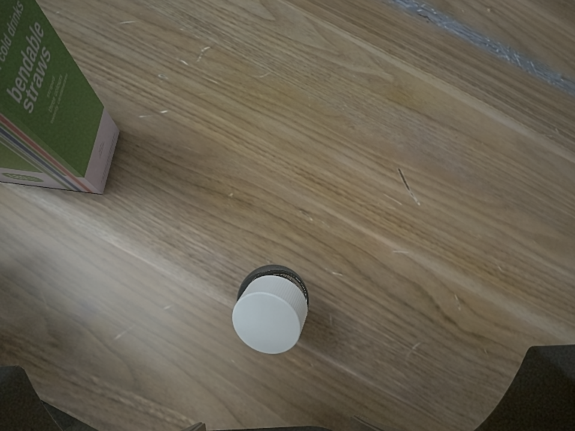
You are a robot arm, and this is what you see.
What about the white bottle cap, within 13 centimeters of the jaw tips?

Yes.

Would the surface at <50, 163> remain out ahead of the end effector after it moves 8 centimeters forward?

Yes.

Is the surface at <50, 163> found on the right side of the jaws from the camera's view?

No.

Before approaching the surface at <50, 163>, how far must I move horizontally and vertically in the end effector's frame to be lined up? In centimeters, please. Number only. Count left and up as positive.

[+13.9, +9.0]

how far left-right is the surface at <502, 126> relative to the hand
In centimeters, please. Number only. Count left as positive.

-23.3

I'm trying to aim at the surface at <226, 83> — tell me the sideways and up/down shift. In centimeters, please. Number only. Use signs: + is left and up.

[+4.0, +14.3]

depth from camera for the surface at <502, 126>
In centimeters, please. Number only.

34.4

